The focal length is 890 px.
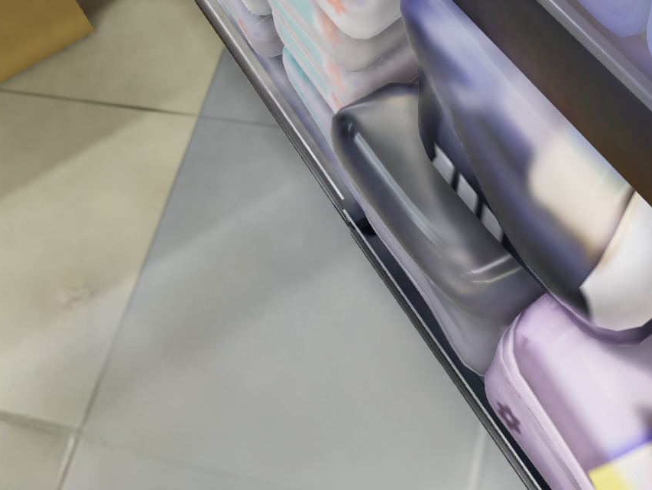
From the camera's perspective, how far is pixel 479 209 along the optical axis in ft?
1.35

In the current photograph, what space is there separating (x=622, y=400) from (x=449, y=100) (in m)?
0.14

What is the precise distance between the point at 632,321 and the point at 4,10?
0.67m

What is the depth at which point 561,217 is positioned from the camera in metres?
0.32

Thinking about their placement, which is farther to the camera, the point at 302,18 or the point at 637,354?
the point at 302,18

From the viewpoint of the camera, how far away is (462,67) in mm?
361

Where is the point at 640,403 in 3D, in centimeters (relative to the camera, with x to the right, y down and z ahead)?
(12.9, 6.5, 36.4)

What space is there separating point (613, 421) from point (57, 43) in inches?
26.67

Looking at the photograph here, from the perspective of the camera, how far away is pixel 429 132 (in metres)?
0.43

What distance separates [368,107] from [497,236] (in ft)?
0.35

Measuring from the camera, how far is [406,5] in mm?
385

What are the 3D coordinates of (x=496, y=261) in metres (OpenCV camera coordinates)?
(0.078, 0.007, 0.406)

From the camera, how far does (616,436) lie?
0.36m

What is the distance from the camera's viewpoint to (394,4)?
414 millimetres

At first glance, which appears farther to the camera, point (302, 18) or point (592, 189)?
point (302, 18)

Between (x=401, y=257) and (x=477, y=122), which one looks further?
(x=401, y=257)

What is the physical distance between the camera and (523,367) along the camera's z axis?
0.40m

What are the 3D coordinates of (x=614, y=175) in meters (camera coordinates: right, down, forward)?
(0.101, -0.024, 0.311)

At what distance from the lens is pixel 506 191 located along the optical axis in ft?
1.13

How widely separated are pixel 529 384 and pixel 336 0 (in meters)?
0.20

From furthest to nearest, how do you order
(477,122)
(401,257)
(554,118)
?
1. (401,257)
2. (477,122)
3. (554,118)

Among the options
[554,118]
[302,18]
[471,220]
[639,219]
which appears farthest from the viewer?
[302,18]

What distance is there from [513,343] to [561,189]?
0.10 metres
